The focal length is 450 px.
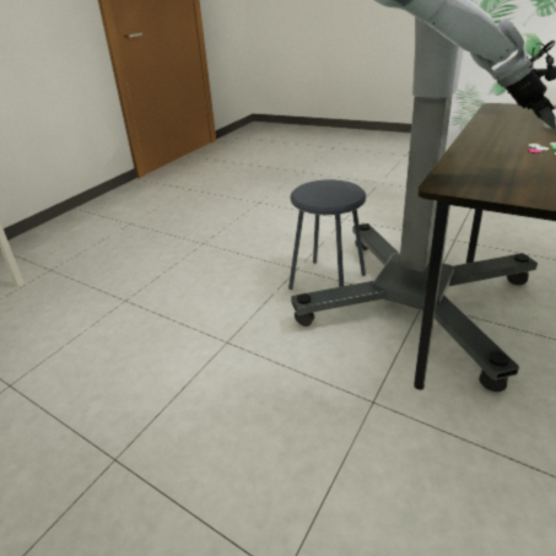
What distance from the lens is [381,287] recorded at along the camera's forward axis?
185.8cm

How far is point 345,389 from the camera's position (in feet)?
5.301

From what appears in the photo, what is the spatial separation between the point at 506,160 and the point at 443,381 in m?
0.761

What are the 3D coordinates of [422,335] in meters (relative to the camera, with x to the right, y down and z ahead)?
(0.446, 0.174, 1.482)

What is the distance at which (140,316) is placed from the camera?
1.990 m

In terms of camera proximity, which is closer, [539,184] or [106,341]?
[539,184]

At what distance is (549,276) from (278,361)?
1.296 metres

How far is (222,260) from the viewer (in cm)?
234.9

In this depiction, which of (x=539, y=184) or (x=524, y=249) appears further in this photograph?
(x=524, y=249)

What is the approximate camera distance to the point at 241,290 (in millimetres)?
2123

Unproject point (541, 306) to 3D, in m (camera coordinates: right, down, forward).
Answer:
(1.057, 0.103, 1.948)

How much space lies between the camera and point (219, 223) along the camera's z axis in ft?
8.882

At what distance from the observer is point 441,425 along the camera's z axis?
1492mm

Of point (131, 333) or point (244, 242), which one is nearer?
point (131, 333)

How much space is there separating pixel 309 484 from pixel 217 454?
287 millimetres

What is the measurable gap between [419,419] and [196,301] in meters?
1.043

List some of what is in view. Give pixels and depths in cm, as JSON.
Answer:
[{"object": "stool", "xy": [334, 196], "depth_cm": 184.8}]

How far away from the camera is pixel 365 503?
4.243 ft
